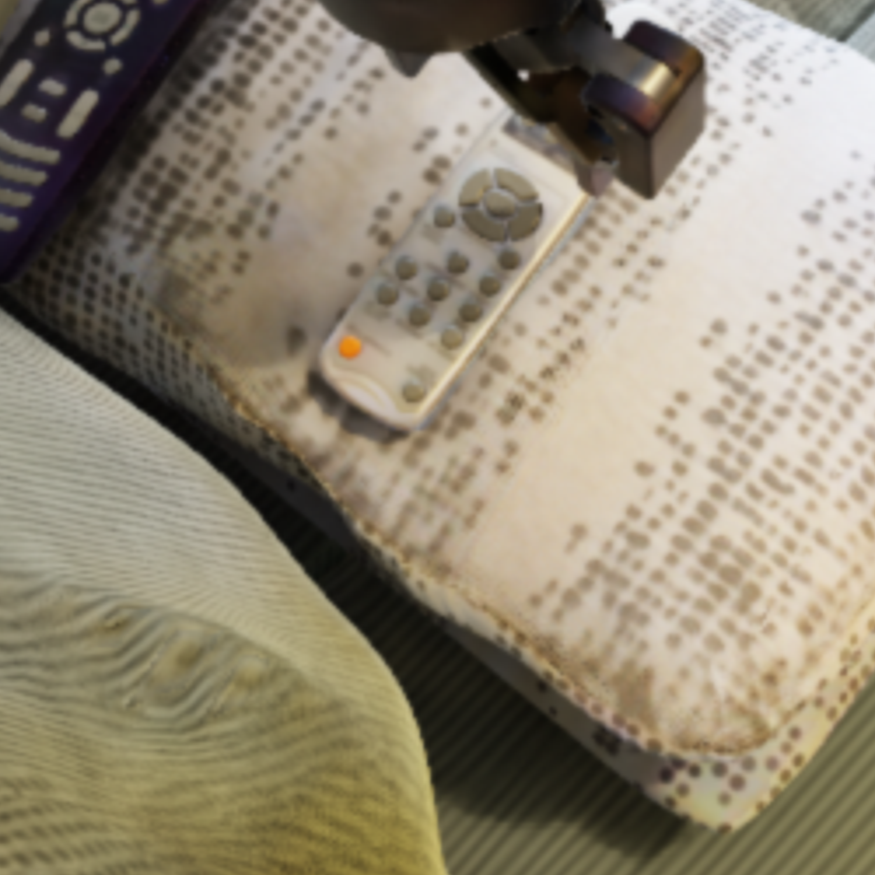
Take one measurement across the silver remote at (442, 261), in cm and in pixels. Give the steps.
Physical size: about 4.6 cm
Opposite edges: (402, 231), (508, 311)
Size in the image = sqrt((508 - 402)^2 + (311 - 231)^2) = 133 px
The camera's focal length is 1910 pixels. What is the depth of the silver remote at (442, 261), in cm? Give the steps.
Depth = focal length * physical size / size in the image = 1910 * 4.6 / 133 = 66.1 cm
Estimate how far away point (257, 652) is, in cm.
50.6
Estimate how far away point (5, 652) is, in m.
0.453
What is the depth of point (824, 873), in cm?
70.6
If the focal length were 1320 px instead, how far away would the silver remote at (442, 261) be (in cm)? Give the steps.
Depth = focal length * physical size / size in the image = 1320 * 4.6 / 133 = 45.7 cm
